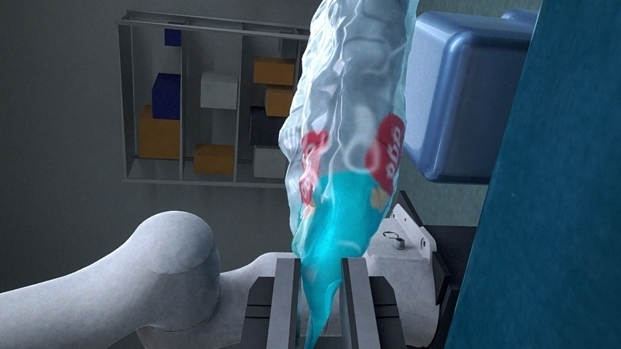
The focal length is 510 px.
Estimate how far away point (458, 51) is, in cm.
61.1
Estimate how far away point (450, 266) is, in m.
0.67
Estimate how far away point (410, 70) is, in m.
0.74
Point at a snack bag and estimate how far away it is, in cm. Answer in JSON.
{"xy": [352, 199], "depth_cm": 16.2}
